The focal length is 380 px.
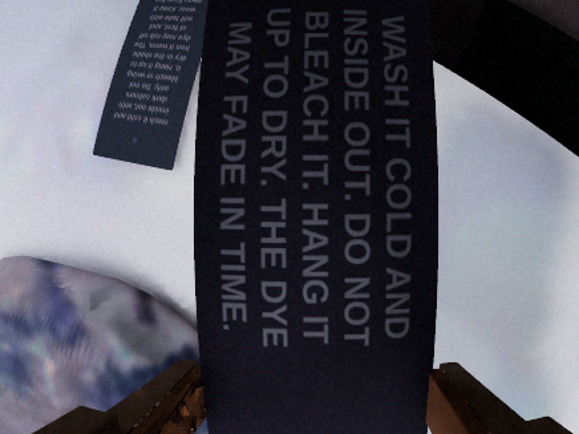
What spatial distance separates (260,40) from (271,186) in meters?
0.03

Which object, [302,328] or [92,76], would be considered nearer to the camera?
[302,328]

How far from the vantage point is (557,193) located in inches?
7.17

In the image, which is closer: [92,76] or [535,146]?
[535,146]

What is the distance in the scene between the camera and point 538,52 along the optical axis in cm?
79.3

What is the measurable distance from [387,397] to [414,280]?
26 millimetres

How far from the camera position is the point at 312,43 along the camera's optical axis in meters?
0.07

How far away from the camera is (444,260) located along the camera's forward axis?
191mm

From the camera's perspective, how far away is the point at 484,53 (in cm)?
81.3

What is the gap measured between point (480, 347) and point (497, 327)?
0.049ft

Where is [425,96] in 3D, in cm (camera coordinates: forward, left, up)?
(7.0, -2.7, 2.4)

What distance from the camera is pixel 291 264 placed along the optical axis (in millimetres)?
73

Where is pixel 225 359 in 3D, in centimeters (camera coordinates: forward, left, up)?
(7.5, 1.4, -2.9)

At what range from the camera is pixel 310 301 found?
0.07 metres

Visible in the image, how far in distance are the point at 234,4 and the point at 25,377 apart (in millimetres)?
223

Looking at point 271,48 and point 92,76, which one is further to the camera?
point 92,76

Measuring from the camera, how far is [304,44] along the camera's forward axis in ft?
0.23

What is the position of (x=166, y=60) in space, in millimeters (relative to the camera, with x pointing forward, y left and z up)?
(207, 75, 91)

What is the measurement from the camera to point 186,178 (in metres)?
0.21

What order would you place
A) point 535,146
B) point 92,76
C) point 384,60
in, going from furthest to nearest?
point 92,76, point 535,146, point 384,60

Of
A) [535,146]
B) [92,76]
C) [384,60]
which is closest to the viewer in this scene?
[384,60]

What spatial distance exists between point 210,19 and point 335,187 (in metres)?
0.04

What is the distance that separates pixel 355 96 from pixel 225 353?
0.190 ft
